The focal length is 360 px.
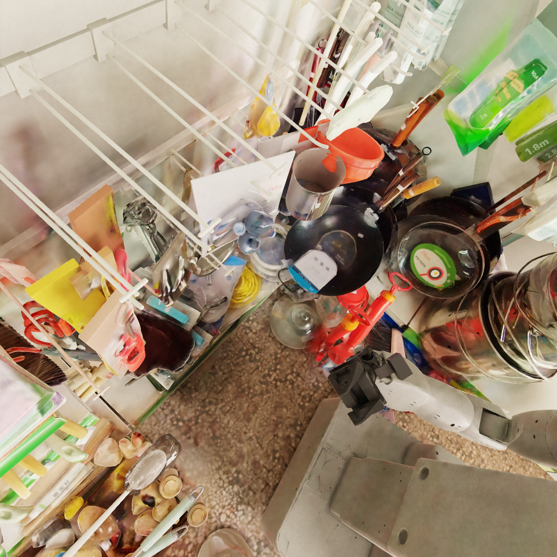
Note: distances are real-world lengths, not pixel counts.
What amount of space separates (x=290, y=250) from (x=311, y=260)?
82 mm

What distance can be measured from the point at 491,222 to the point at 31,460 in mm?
1229

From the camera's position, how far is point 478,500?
56.9 centimetres

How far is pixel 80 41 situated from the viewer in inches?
17.28

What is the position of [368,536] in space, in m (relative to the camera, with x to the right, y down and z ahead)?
(0.211, 0.605, 0.843)

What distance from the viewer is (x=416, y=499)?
0.689 m

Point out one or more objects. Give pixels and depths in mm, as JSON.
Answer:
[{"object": "light brown cylinder", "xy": [198, 514], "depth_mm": 914}, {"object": "black wok", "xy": [357, 242], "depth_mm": 1305}, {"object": "frying pan", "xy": [429, 255], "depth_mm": 1251}, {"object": "steel mug", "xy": [310, 167], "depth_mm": 570}]

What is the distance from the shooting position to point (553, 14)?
27.00 inches

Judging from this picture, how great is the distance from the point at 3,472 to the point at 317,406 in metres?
1.072

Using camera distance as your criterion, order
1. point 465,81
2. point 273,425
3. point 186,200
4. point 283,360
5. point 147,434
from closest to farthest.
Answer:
point 186,200
point 465,81
point 147,434
point 273,425
point 283,360

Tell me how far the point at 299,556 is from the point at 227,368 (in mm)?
620

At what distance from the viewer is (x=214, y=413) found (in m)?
1.300

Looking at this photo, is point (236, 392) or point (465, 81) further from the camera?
point (236, 392)

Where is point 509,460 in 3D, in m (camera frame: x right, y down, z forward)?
(0.988, 0.779, 1.535)

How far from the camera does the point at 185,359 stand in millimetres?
1036

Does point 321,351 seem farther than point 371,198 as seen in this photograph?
Yes

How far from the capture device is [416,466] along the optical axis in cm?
74.5

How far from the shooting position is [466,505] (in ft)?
1.914
